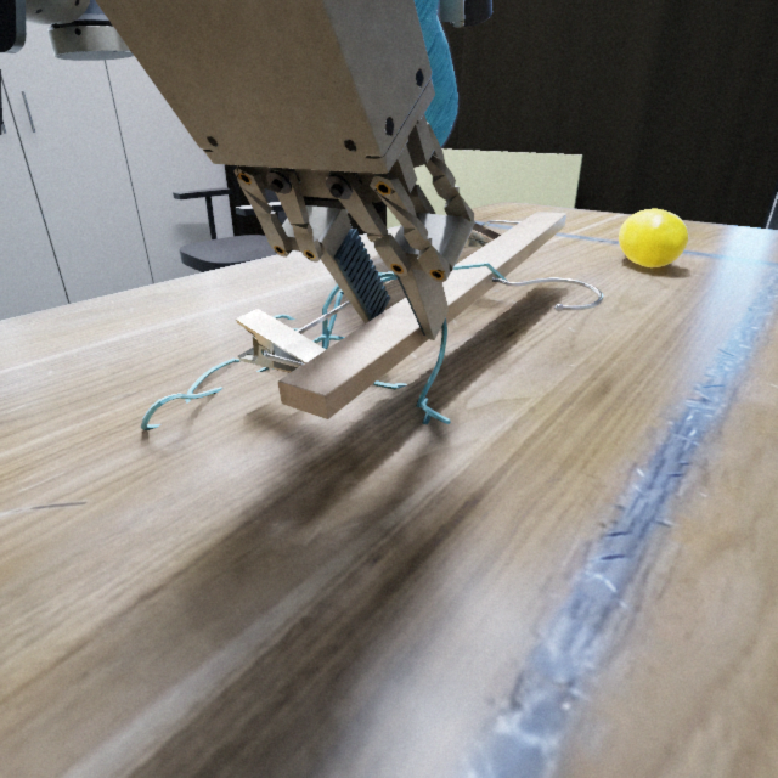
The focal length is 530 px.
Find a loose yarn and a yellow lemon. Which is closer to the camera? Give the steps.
Loose yarn: at (161, 402), depth: about 25.1 cm
Yellow lemon: at (664, 235), depth: about 51.5 cm
Depths: 25.1 < 51.5
Closer to the camera: loose yarn
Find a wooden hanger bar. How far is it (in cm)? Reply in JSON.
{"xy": [343, 362], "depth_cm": 23.9}
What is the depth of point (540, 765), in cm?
13.3
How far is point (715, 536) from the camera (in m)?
0.205
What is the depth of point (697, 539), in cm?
20.4
